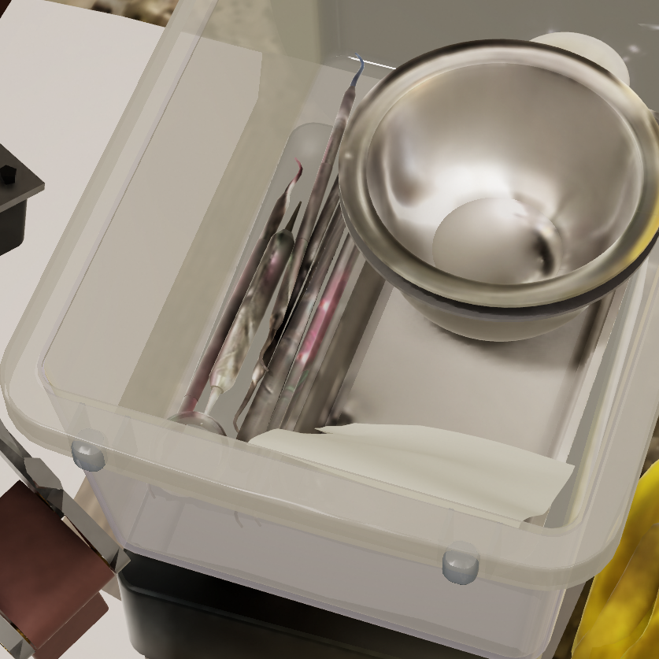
Operator: Could you tell me how far apart the surface at (607, 607) and the probe at (316, 194) really are (inches)? Round it. Say it as you would aloud.
Robot: Seven inches.
Operator: Could you tell me how far apart the surface at (478, 195) and the tweezers at (272, 378) really are (inches)? Round it. Say it as you would aloud.
Robot: Four inches.
Operator: Could you tell me how far apart the round steel bowl at (493, 182) and the surface at (394, 648) really are (inches)? Round it. Say it as you would aloud.
Robot: Seven inches.
Operator: Could you tell me how far apart the surface at (11, 219) and the surface at (326, 411) really are (inches)? Round it. Say it as you would aloud.
Robot: Twelve inches.
Operator: Could you tell me how far apart the thick metal instrument at (253, 317) and the surface at (505, 422) really are (inches)? Round it. Say it as you would aloud.
Robot: Four inches.
Operator: I'm checking: the thick metal instrument at (253, 317) further than 17 inches from the camera?
Robot: Yes.
